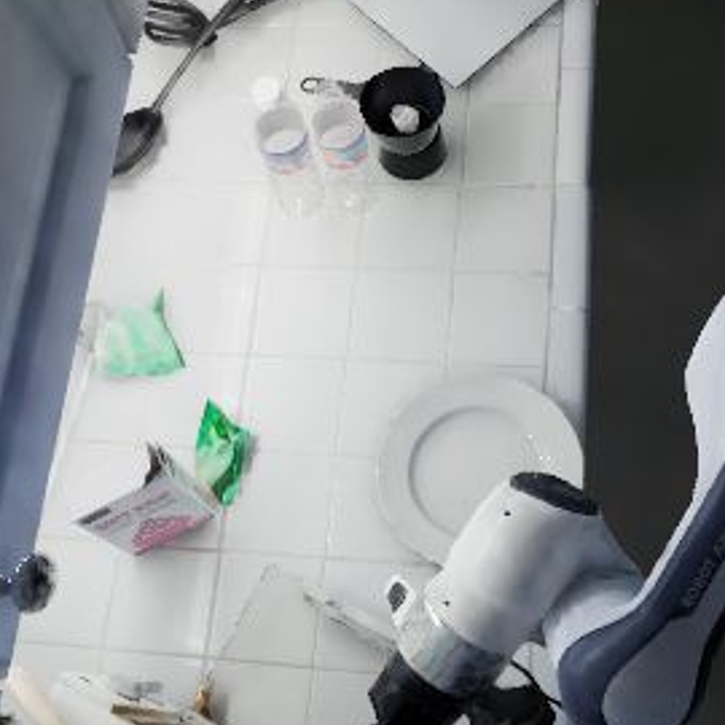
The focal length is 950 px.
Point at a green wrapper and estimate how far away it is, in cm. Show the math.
Position in the image: (127, 339)
Edges: (97, 352), (169, 330)
Apparent size = sqrt((169 - 97)^2 + (352 - 330)^2) = 75 px
Actual size: about 8.4 cm
Distance = focal length * actual size / apparent size = 950 * 8.4 / 75 = 106.4 cm
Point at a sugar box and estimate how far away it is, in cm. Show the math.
Position in the image: (135, 516)
Edges: (84, 528), (191, 475)
Apparent size = sqrt((191 - 84)^2 + (528 - 475)^2) = 119 px
Actual size: about 11.8 cm
Distance = focal length * actual size / apparent size = 950 * 11.8 / 119 = 94.2 cm
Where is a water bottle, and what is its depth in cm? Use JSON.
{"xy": [353, 191], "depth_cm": 105.3}
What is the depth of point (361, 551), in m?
0.988
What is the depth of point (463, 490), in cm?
98.4
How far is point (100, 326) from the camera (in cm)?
109.7
